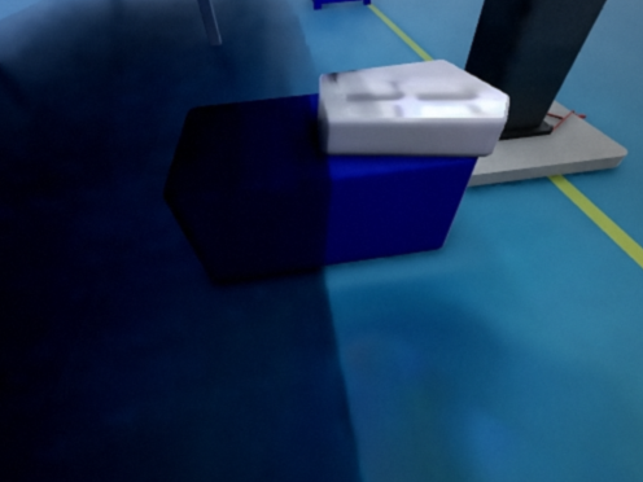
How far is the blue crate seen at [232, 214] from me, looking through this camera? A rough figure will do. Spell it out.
forty-three centimetres
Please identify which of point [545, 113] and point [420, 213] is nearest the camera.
point [420, 213]
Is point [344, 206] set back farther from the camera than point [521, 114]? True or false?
false
